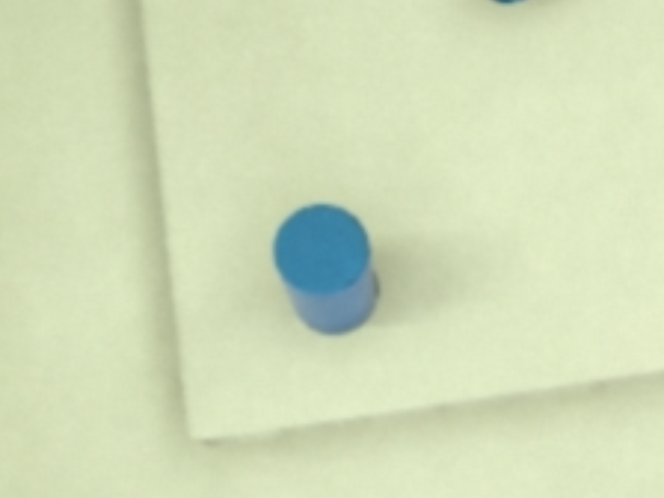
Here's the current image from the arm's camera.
* **the point at column 333, row 108 minus the blue peg at column 333, row 238 depth (meters):** 0.044
* **camera-to-point at column 606, row 431 distance (meters):** 0.291
* **the point at column 84, row 413 camera depth (meters):** 0.297
